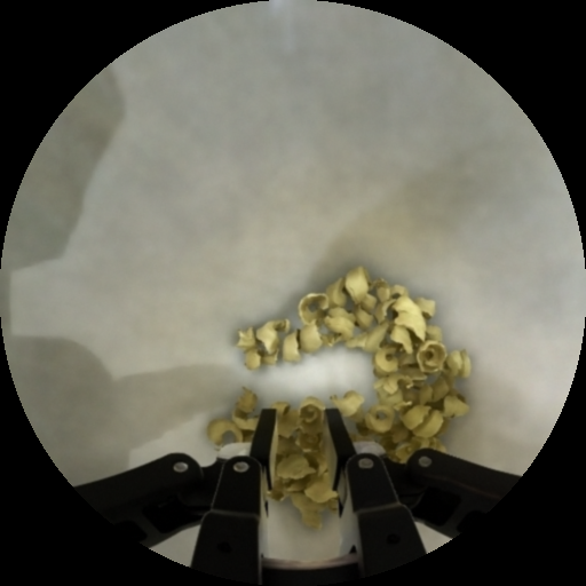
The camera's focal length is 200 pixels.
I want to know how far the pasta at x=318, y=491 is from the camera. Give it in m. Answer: 0.074 meters
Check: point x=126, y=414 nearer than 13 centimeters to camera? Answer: yes
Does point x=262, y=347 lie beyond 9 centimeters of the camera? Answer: yes
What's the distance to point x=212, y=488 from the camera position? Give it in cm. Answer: 3.5 centimeters
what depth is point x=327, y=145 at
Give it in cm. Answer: 5.5 centimeters
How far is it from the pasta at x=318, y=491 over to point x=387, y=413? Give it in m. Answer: 0.063 meters
